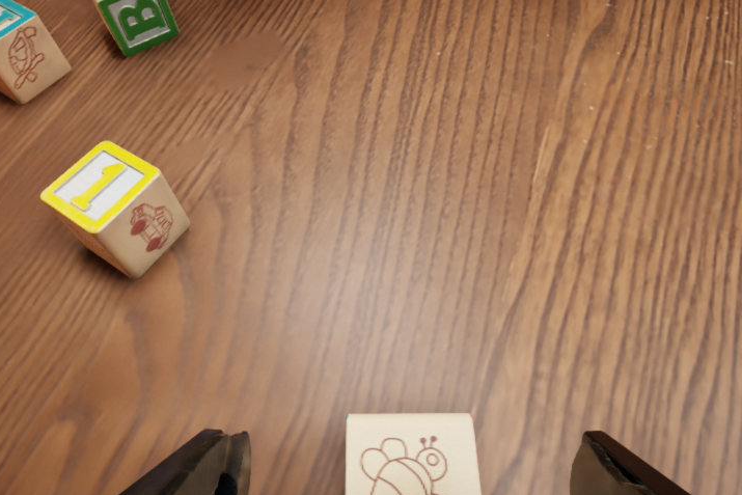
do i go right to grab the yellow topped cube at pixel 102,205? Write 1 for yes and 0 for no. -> 0
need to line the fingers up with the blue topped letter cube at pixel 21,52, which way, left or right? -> Left, judging by the image.
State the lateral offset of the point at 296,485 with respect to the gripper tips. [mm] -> 27 mm to the left, approximately.
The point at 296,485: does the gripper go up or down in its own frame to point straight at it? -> To aim directly at the point at 296,485, the end effector must shift, in its own frame, down.
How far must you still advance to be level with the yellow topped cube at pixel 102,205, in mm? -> The yellow topped cube at pixel 102,205 is 82 mm ahead.
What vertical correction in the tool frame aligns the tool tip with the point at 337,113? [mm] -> For the arm to point straight at the point at 337,113, its up/down shift in the end effector's frame is 38 mm up.
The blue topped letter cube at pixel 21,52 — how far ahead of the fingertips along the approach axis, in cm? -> Roughly 16.4 cm.
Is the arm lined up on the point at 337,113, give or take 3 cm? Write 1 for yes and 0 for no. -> 0
